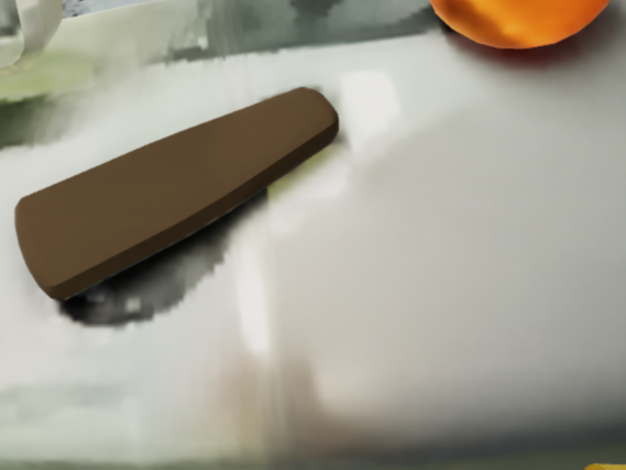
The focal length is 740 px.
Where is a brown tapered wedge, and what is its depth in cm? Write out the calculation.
Position in the image: (133, 201)
Edges: (24, 258), (332, 104)
Size in the image = sqrt((332 - 24)**2 + (258 - 104)**2) = 344 px
Actual size ~ 5.8 cm
Depth = focal length * actual size / size in the image = 740 * 5.8 / 344 = 12.5 cm
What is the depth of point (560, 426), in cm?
10.9
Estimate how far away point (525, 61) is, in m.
0.14
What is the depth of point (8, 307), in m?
0.12
